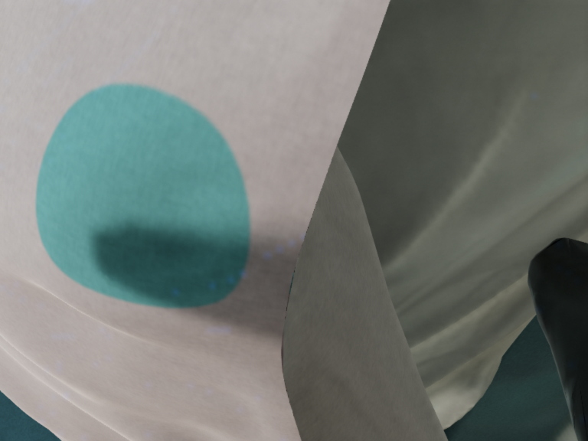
Q1. Looking at this photo, is the surface at (108, 96) farther from the camera than the surface at (350, 157)? (Y/N)
A1. N.

Q2. Looking at this photo, is the surface at (50, 236) farther from the camera than the surface at (181, 422)? (Y/N)
A2. N.

Q3. Looking at this photo, is the surface at (232, 429) farther from the camera than the surface at (455, 437)? (Y/N)
A3. N.

Q4. Estimate the distance from the camera to the surface at (75, 439). In centimetres, please. Round it.
A4. 30

Q5. If you measured straight from the surface at (50, 236) to the surface at (75, 439) with a ruler, what would you get in centimetres? Round it.
A5. 21

Q6. In the actual world, the surface at (455, 437) is how far from the surface at (350, 157) in centimetres? Round it.
A6. 56

